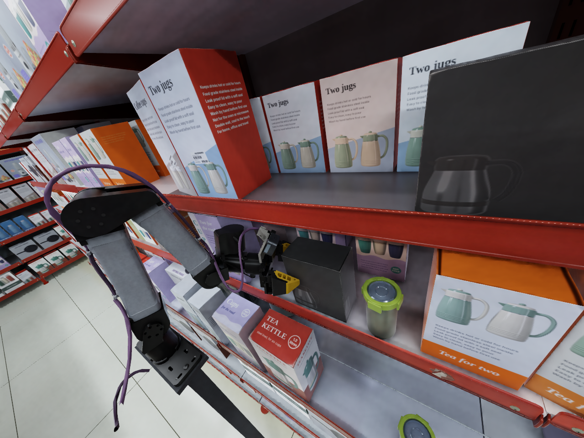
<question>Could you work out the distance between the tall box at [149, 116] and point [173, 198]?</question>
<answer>approximately 19.4 cm</answer>
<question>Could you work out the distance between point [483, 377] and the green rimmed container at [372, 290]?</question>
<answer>approximately 22.6 cm</answer>
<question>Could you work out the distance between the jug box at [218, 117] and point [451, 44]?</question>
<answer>approximately 37.8 cm</answer>
